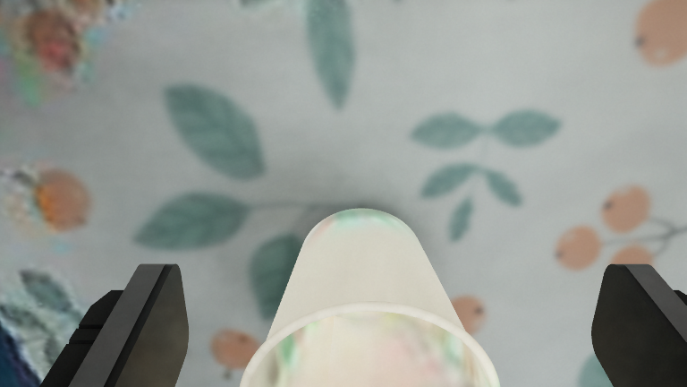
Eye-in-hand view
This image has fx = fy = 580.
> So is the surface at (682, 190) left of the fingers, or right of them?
right
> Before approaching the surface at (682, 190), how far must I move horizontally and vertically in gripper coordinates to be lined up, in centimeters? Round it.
right: 12 cm; down: 3 cm
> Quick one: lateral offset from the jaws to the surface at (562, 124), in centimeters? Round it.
right: 7 cm
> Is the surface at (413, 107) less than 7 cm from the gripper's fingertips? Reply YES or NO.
NO
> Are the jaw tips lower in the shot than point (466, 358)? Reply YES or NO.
NO
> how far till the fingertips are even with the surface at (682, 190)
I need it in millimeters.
approximately 104 mm
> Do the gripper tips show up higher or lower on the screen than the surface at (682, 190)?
lower
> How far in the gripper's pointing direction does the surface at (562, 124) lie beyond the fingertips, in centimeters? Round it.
approximately 10 cm
